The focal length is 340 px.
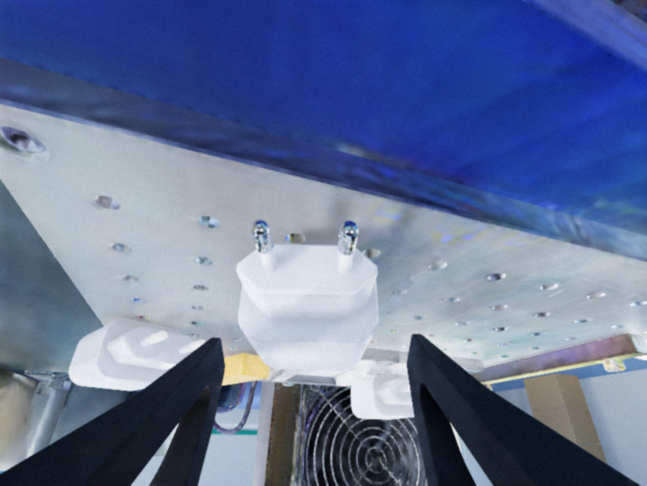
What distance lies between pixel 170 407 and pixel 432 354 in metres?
0.066

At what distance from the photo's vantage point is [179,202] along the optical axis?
0.087 meters

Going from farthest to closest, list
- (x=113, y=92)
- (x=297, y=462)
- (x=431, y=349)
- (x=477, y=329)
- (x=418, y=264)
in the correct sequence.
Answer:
(x=297, y=462) → (x=477, y=329) → (x=418, y=264) → (x=431, y=349) → (x=113, y=92)

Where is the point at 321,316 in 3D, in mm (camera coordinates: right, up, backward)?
(-1, -21, -96)

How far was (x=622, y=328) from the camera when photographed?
17.4cm

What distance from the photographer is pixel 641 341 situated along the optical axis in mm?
181

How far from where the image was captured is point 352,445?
28.1 centimetres

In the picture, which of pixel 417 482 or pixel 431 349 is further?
pixel 417 482

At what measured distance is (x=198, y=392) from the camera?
9.1 cm

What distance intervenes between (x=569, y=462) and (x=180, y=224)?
0.320 feet

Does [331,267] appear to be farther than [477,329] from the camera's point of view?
No

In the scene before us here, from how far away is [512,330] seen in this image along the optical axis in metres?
0.179

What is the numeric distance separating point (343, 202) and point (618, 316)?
15.8 centimetres

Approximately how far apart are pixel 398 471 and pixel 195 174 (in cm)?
29.9

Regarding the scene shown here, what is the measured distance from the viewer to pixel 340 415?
0.294 metres

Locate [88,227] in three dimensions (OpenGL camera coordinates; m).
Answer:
(-0.068, 0.004, -0.098)

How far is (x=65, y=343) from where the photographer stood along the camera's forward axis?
0.255 m
